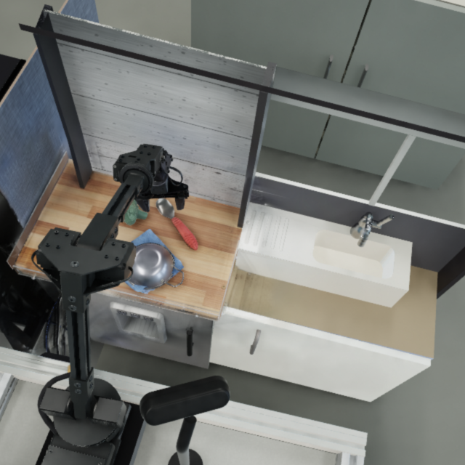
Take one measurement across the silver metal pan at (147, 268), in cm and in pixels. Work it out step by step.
True span ≈ 8.3 cm
Opposite edges: (153, 289), (164, 247)
Span in pixels = √((164 − 153)² + (289 − 247)²) = 43 px
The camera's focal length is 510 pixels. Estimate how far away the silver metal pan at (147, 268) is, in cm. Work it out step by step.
Distance from the camera = focal length × true span ÷ span in pixels = 510 × 8.3 ÷ 43 = 98.4 cm
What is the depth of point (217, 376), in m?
0.546
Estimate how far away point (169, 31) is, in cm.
202.8
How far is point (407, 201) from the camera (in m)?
1.787
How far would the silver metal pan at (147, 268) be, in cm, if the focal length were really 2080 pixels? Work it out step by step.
Distance from the camera = focal length × true span ÷ span in pixels = 2080 × 8.3 ÷ 43 = 401.5 cm
